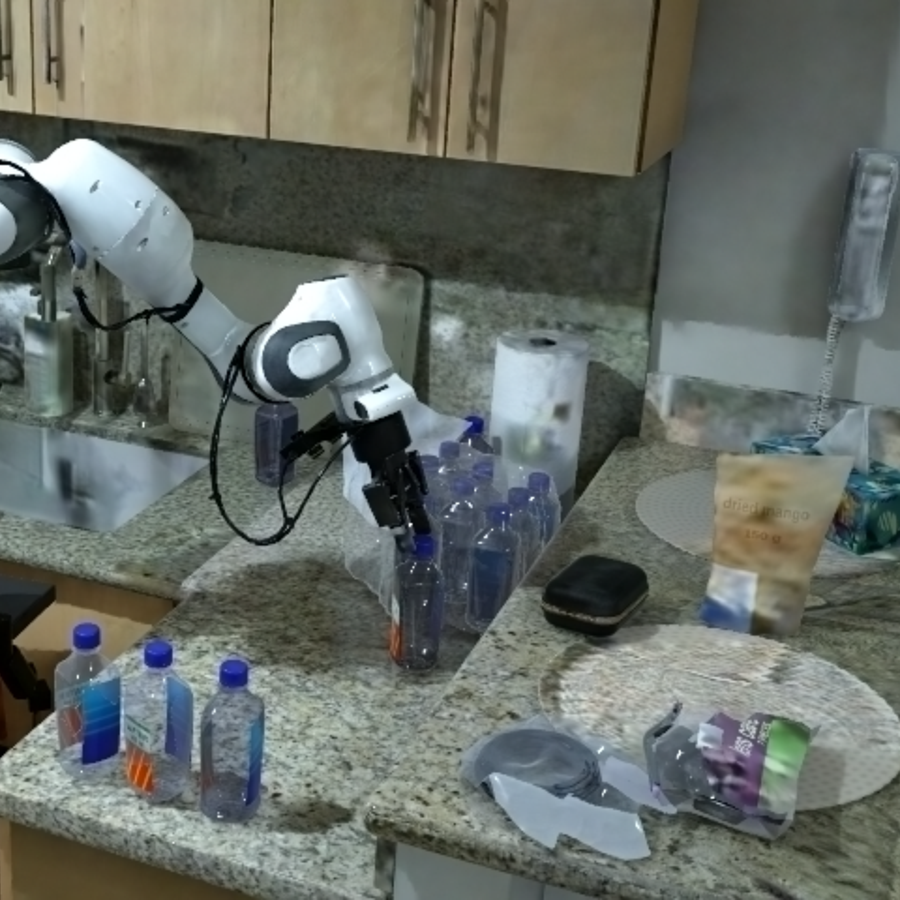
Is the water bottle at (240, 726) more than 10 centimeters in width?
Answer:
no
Could you tell me how far apart the water bottle at (240, 726) and the clear plastic packaging at (550, 786) really are? In centimeters, please.
Answer:
33 centimeters
At what distance from the camera does the water bottle at (240, 726) appear? In centimeters, please.
Answer:
158 centimeters
